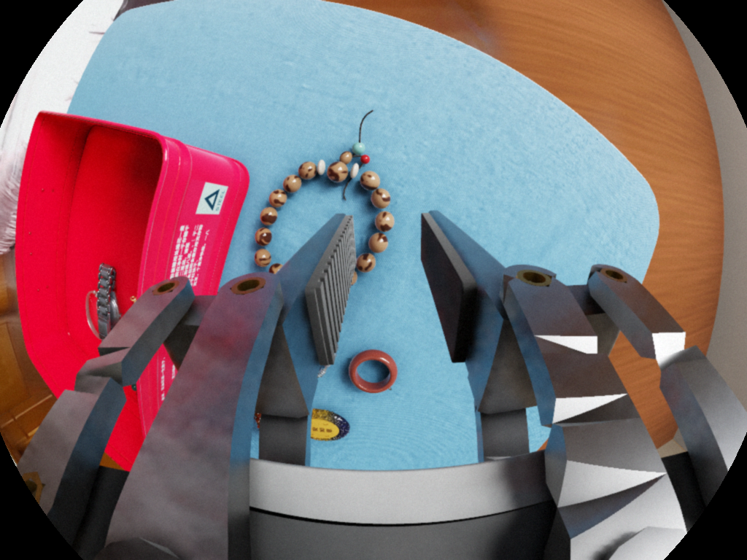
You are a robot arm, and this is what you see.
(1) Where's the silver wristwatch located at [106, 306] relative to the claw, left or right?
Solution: left
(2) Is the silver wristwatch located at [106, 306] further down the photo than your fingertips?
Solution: yes
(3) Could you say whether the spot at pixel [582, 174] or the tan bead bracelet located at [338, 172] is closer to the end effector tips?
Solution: tan bead bracelet located at [338, 172]
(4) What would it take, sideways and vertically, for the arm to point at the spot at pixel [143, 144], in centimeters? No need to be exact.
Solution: left by 18 and up by 6
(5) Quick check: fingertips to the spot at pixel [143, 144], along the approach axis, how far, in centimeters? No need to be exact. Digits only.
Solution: 6
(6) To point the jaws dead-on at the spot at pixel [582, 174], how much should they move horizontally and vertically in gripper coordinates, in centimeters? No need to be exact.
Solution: right by 12 and up by 4
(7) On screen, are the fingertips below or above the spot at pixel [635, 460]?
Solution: above
